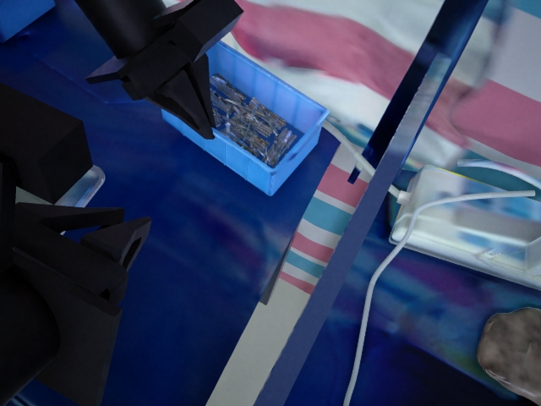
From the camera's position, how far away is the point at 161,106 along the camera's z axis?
0.388 metres

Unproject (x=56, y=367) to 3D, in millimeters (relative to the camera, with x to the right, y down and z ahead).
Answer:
(-99, 76, 201)

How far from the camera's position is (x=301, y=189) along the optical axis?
46.4 centimetres

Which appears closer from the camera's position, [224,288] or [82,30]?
[224,288]

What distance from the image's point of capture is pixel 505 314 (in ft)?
1.329

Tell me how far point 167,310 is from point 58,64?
1.060ft

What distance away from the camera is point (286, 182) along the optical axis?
46.6 centimetres

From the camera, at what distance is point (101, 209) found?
0.260 m

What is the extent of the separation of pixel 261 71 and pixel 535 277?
0.333 metres

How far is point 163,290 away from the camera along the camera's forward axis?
40.1 cm

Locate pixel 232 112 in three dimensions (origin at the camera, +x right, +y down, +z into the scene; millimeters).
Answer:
(-41, -99, 470)

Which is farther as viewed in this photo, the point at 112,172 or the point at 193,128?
the point at 112,172

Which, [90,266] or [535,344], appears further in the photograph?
[535,344]

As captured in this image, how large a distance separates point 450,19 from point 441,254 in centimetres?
22.2

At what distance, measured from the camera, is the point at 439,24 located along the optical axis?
31.4 cm

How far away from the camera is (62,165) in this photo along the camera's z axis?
0.497ft

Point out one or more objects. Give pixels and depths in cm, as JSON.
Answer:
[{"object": "white cable", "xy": [480, 194], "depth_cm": 37.7}]

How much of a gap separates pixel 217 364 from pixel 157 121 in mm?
268
